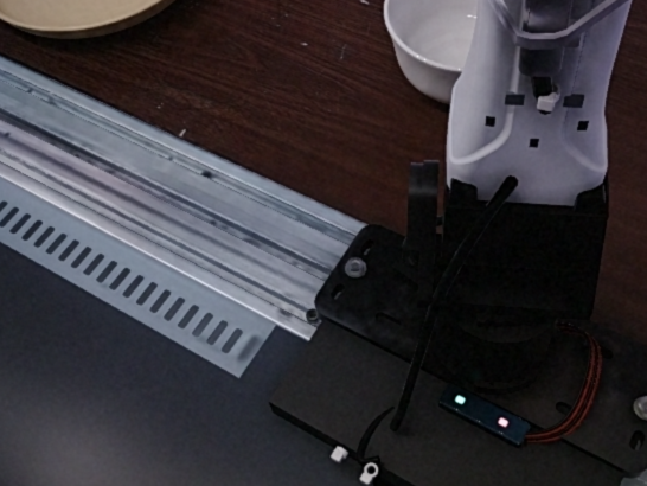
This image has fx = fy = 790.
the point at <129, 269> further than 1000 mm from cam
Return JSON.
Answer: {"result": false}
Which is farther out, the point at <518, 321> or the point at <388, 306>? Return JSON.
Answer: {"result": "point at <388, 306>"}
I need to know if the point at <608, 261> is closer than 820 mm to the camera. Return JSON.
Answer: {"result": true}
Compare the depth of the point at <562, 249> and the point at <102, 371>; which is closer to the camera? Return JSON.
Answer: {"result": "point at <562, 249>"}
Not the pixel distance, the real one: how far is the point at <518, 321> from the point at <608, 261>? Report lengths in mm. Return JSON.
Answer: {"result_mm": 141}
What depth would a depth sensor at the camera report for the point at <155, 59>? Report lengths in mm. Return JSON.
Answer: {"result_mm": 622}
